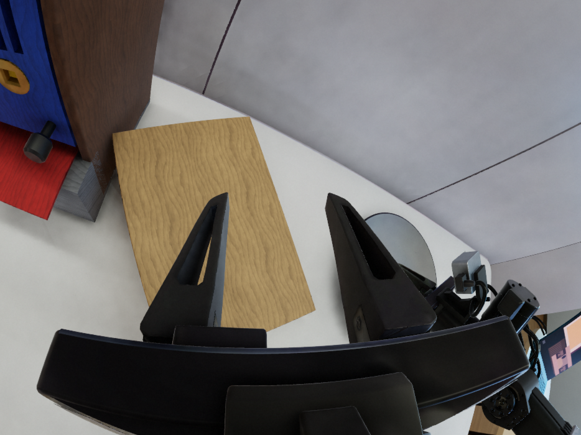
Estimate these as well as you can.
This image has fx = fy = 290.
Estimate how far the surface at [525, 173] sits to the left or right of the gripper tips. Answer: The left/right displacement of the surface at [525, 173] relative to the tool tip is 39.4 cm right.
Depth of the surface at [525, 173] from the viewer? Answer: The surface at [525, 173] sits 30.8 cm from the camera.
